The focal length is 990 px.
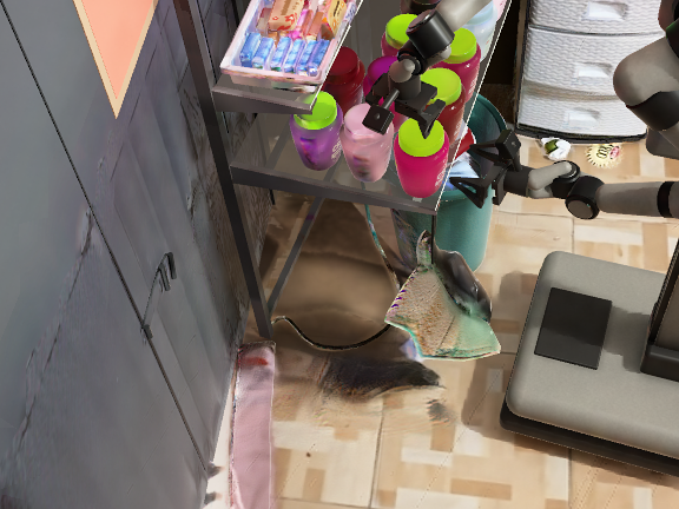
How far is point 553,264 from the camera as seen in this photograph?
2.519 m

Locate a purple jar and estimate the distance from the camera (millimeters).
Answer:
(314, 153), 2001 millimeters

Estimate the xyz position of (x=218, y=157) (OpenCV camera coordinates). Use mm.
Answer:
(-255, -206, 2083)

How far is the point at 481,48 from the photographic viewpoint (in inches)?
84.61

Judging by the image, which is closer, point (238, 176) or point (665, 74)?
point (665, 74)

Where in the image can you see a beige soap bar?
[281,14]

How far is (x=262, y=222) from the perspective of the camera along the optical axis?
9.270ft

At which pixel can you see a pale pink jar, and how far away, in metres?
(360, 159), 1.948 metres

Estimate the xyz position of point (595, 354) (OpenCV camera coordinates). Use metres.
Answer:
(0.603, 0.234, 2.350)

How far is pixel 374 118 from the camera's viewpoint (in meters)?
1.734

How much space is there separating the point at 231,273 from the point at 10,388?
1210 millimetres

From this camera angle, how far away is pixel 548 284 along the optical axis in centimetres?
248.4

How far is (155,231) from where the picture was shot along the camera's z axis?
6.139 ft

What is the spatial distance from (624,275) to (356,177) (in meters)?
0.841

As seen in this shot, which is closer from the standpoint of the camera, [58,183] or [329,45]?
[58,183]

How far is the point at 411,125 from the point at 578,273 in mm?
792

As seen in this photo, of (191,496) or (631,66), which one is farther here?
(191,496)

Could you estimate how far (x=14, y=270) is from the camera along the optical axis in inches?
51.16

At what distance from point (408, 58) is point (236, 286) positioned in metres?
1.052

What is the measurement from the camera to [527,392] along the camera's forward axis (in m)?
2.311
